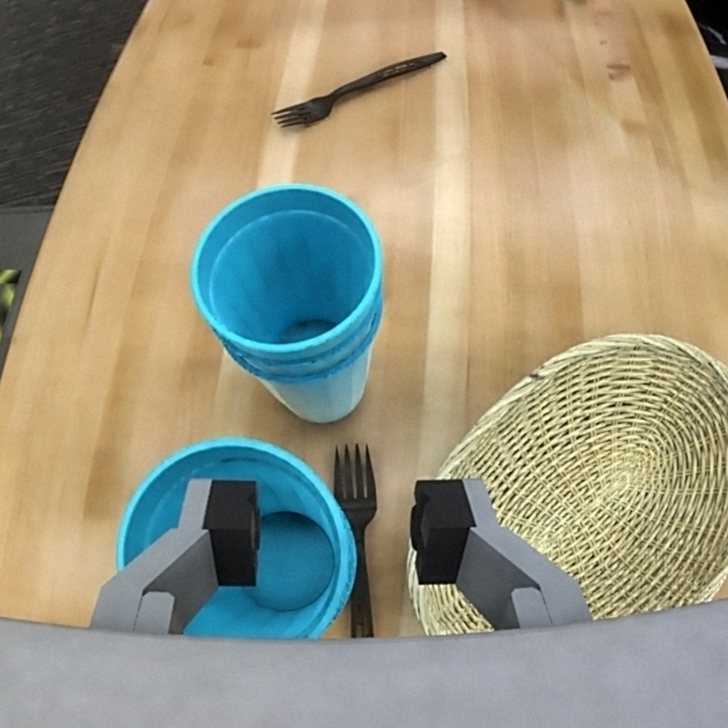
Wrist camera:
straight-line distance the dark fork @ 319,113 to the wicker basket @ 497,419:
29 centimetres
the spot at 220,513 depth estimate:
11 centimetres
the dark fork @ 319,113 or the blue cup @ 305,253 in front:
the blue cup
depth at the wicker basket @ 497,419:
30 centimetres
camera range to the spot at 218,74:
47 centimetres
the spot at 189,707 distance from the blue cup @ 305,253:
24 centimetres
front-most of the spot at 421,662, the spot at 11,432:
the spot at 421,662
